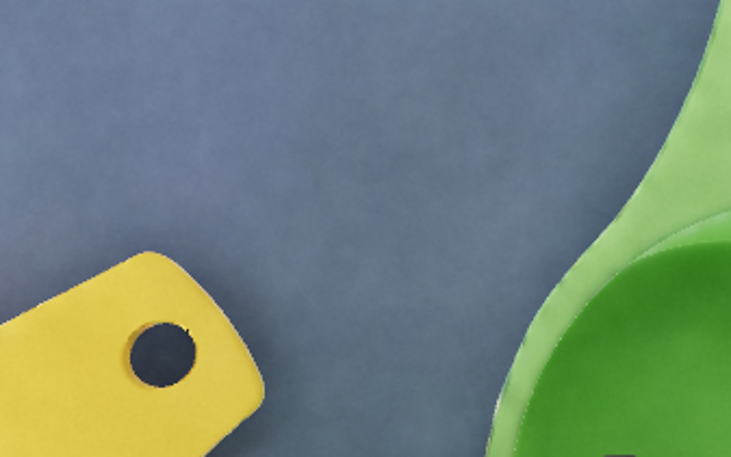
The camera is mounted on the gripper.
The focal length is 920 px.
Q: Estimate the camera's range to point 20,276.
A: 15.9 cm.
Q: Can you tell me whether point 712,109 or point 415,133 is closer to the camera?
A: Point 712,109.
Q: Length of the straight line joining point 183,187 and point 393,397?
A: 5.0 cm.
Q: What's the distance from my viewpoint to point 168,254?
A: 15.8 cm.
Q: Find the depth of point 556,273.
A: 15.3 cm.
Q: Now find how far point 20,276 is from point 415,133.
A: 7.1 cm.
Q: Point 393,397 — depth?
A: 15.3 cm.
